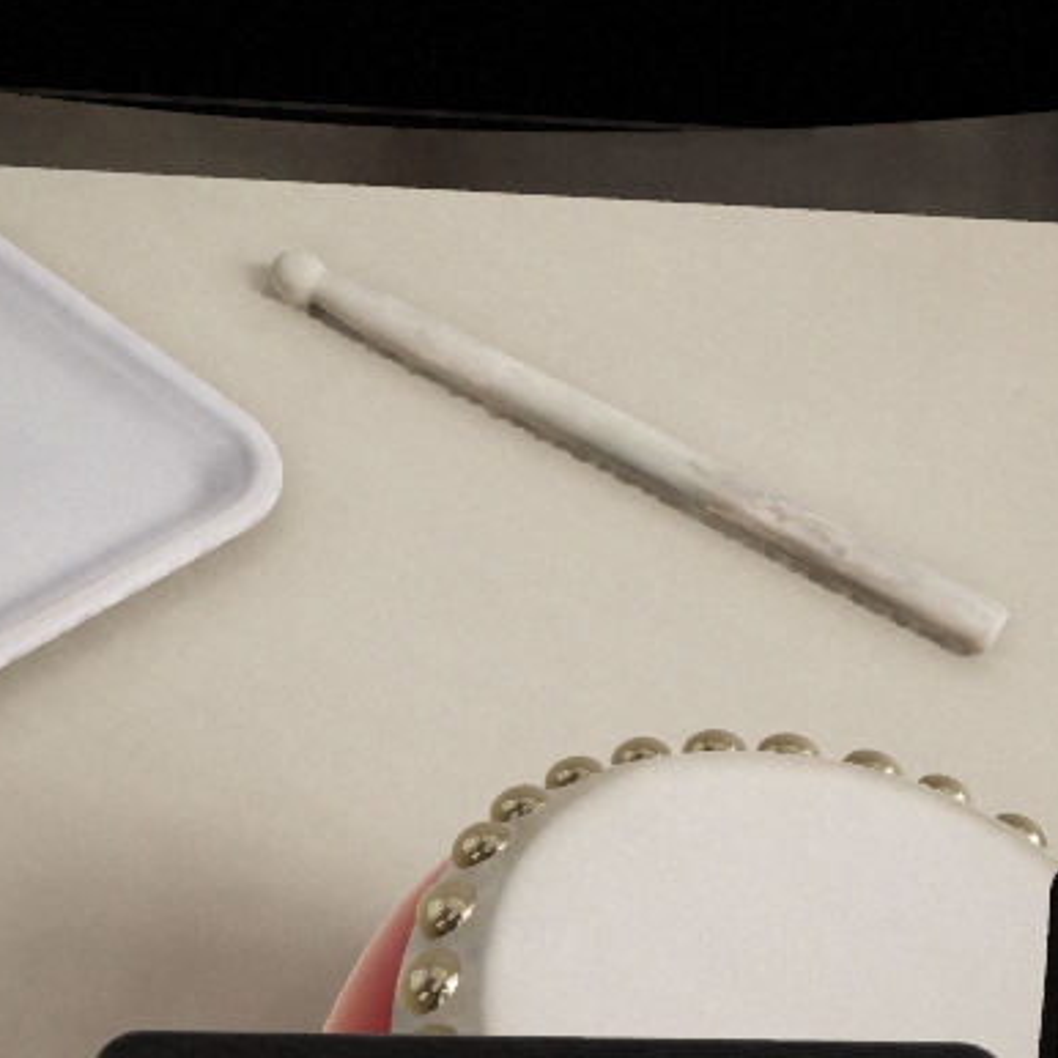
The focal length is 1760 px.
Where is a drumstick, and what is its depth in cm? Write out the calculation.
Position in the image: (812, 546)
Endpoints: (271, 263), (997, 634)
Span in pixels = sqrt((997 - 271)**2 + (634 - 263)**2) = 815 px
Actual span ~ 22.5 cm
Distance from the camera = focal length * actual span / span in pixels = 1760 * 22.5 / 815 = 48.6 cm
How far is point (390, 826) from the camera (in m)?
0.374
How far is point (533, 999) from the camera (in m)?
0.218
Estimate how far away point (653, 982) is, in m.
0.223
